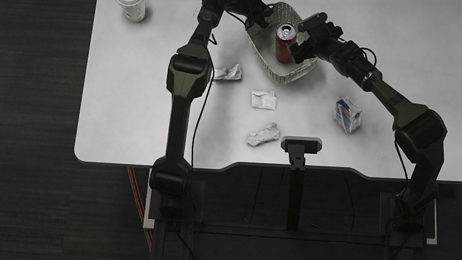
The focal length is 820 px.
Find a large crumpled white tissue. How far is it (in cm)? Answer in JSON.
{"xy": [271, 134], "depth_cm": 224.9}
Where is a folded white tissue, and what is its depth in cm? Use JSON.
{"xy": [261, 101], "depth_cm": 229.7}
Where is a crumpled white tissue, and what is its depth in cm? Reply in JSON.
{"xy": [232, 75], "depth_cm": 230.5}
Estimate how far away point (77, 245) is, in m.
2.936
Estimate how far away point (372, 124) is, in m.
2.263
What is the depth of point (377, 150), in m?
2.233
